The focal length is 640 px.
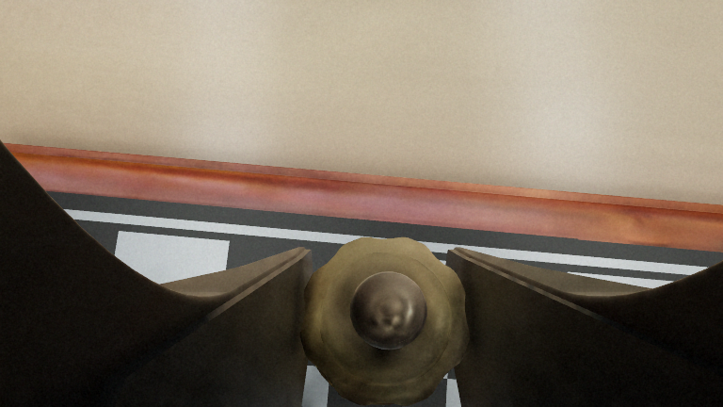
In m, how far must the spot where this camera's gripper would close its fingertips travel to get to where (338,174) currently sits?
0.115

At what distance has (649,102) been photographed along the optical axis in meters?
0.257

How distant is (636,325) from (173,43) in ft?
0.815

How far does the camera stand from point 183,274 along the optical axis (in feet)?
0.733

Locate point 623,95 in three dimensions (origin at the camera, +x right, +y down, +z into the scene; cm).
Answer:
(10.5, -4.3, 25.8)

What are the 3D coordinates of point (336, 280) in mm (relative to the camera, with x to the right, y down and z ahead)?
(-4, 12, 97)

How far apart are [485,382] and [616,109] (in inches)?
7.71

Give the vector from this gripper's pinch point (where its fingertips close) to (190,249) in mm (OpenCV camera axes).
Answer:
(-62, 4, 100)

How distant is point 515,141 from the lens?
25.4 cm

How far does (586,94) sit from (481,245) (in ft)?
0.271

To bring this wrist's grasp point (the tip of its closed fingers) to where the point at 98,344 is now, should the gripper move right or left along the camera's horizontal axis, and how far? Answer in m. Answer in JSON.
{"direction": "left", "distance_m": 0.016}

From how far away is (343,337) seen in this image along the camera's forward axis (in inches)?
3.69

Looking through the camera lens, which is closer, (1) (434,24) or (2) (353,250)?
(2) (353,250)

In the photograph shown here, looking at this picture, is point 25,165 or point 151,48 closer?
point 25,165

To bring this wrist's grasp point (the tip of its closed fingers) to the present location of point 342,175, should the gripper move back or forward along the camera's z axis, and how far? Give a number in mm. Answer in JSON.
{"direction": "forward", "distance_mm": 112}

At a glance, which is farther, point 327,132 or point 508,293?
point 327,132

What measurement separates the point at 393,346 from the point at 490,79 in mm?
197

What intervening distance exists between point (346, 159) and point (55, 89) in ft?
0.398

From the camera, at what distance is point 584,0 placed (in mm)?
267

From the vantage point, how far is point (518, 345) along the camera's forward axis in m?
0.074

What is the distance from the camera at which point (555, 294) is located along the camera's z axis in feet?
0.208

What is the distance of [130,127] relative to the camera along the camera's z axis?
0.838 feet

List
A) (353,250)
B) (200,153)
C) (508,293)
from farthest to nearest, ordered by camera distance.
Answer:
(200,153), (353,250), (508,293)

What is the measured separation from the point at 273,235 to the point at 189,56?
8.8 centimetres

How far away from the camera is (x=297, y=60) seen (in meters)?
0.261

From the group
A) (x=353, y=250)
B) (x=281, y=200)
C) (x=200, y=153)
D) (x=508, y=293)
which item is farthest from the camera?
(x=200, y=153)

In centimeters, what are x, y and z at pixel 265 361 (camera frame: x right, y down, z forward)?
(-1.1, 1.8, 7.5)
